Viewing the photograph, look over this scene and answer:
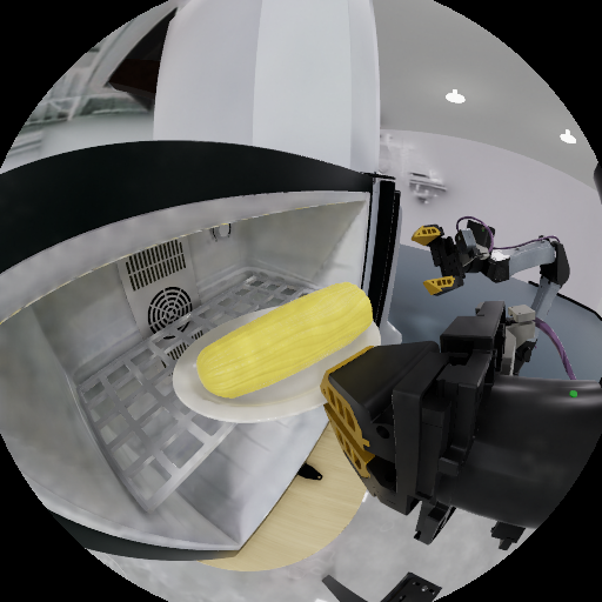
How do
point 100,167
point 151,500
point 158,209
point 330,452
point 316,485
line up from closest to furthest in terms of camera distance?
point 100,167 < point 158,209 < point 151,500 < point 316,485 < point 330,452

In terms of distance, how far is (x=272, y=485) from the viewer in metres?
0.290

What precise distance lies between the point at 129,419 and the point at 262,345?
14.8 centimetres

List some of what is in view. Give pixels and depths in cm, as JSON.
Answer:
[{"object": "yellow corn cob", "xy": [295, 347], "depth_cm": 15.0}]

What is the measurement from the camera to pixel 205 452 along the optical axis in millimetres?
130

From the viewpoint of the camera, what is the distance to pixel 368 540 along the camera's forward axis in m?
0.553

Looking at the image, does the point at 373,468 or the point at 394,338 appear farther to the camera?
the point at 394,338

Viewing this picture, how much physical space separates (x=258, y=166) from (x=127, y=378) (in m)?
0.238

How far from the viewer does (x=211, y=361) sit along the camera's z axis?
0.126 meters

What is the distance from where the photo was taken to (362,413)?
0.233 feet

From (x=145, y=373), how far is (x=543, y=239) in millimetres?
911

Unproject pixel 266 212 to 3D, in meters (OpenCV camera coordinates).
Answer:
(-0.017, -0.043, 0.103)

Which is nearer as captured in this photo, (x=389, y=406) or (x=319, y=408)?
(x=389, y=406)

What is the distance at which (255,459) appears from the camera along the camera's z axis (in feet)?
1.084

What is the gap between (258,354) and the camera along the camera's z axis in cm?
13.7

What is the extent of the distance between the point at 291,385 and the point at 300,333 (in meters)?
0.041

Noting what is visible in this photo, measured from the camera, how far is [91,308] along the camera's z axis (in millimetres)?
180

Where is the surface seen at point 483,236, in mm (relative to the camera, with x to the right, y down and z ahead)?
(412, -144, 379)
